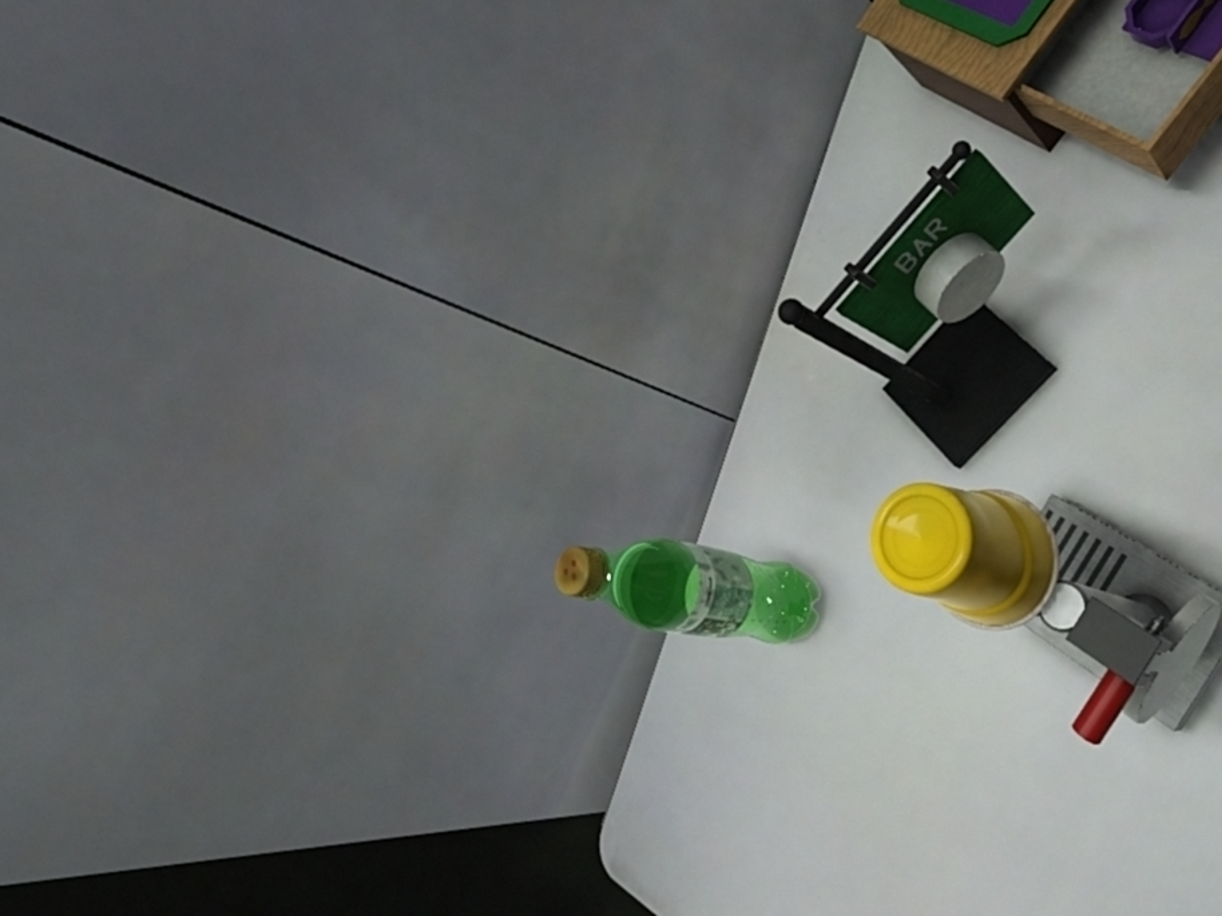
(1) Please tell me the depth of the yellow cup as seen from the camera.
Solution: 436 millimetres
(2) how far away is the yellow cup at (x=932, y=538) from the wooden box at (x=1153, y=100)
Solution: 378 millimetres
(3) Estimate depth: the green plastic soda bottle at (x=717, y=597).
Solution: 638 millimetres
